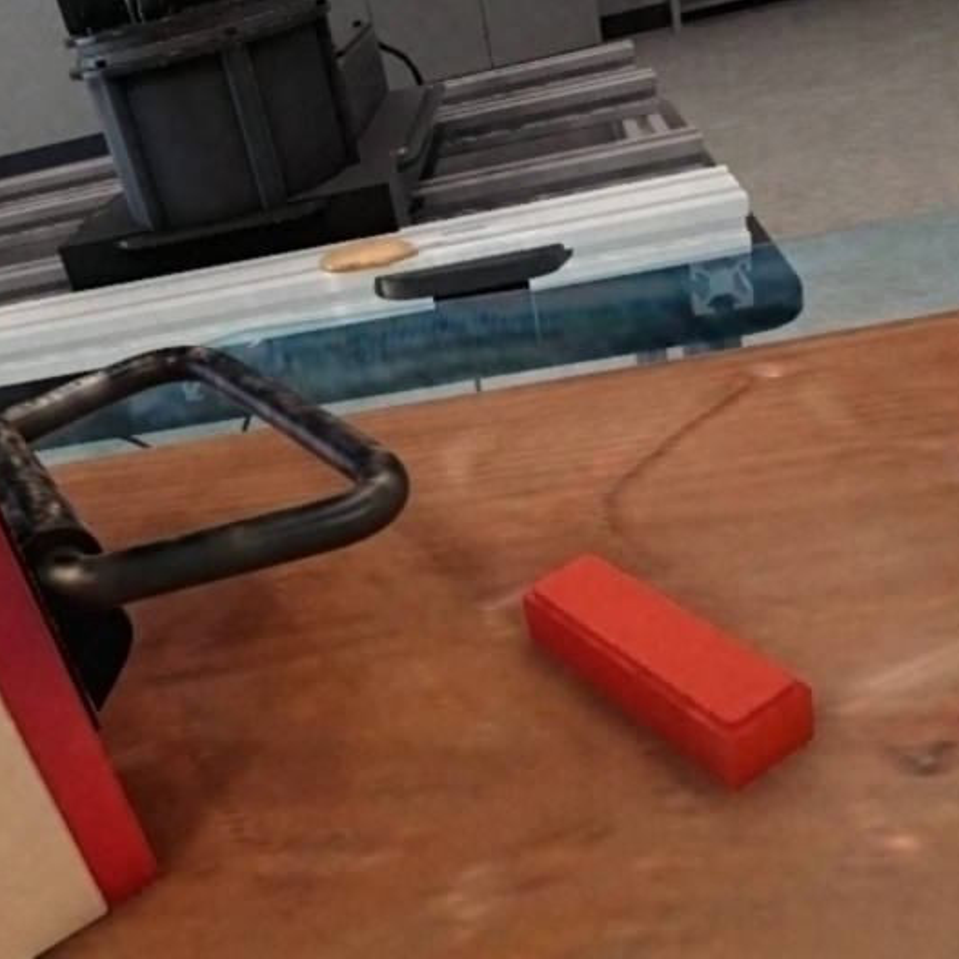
0.0078 m wide hole, the red toy brick located at 726,686 pass or not
a: Yes b: No
b
Figure out the length of the red toy brick located at 726,686.
a: 0.048 m b: 0.117 m c: 0.075 m
a
